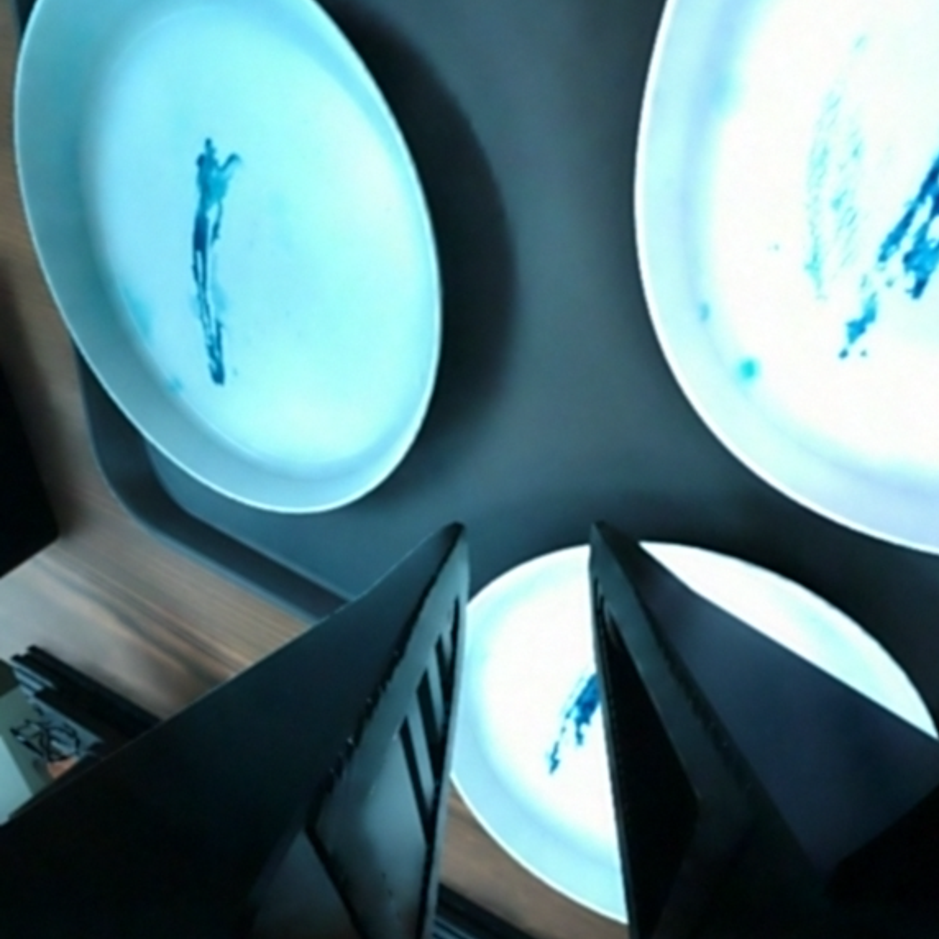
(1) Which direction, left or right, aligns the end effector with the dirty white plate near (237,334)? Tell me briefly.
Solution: Left for the dirty white plate near (237,334).
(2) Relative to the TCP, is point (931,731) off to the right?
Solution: Yes.
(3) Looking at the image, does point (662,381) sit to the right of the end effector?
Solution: Yes.
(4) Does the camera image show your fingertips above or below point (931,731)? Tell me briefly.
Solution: The fingertips appear above point (931,731) in the camera image.
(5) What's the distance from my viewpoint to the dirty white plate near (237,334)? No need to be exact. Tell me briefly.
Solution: Approximately 21 cm.
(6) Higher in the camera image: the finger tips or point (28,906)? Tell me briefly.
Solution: The finger tips are higher in the camera image.
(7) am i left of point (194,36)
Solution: No.
